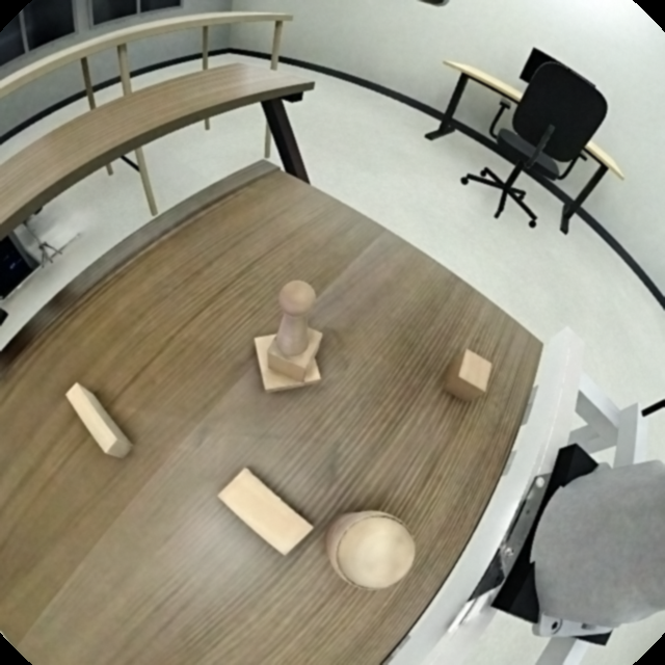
I want to know how far the wooden cube at <474, 372> is from the camera. In centimetres, please.
=> 24.1 cm.
In this image, is the wooden egg cup at <330, 544> over 30 cm away from the camera?
=> No.
Which is farther out, the flat square wooden block at <274, 377> or pixel <306, 530>?
=> The flat square wooden block at <274, 377>.
Let me check the distance from the wooden cube at <474, 372> to pixel <141, 154>. In centimetres, please.
=> 140.7 cm.
Find the distance between pixel <141, 154> and the camera. In centimetres, please.
=> 96.9 cm.
